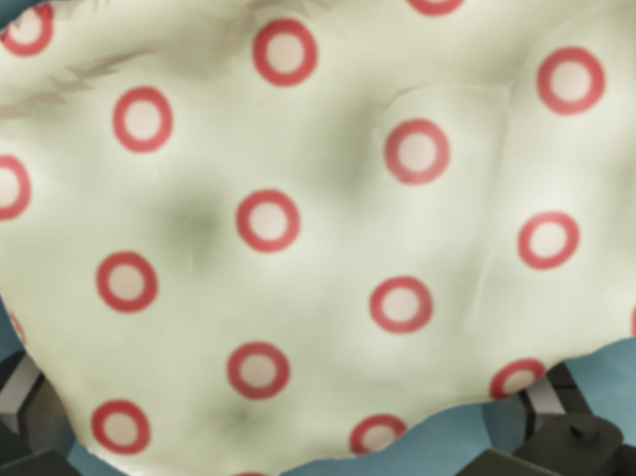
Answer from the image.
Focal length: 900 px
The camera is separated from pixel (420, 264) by 15 cm.
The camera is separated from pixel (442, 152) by 15 cm.
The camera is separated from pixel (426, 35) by 15 cm.
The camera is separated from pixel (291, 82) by 15 cm.
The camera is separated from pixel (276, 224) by 15 cm.
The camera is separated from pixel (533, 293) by 15 cm.
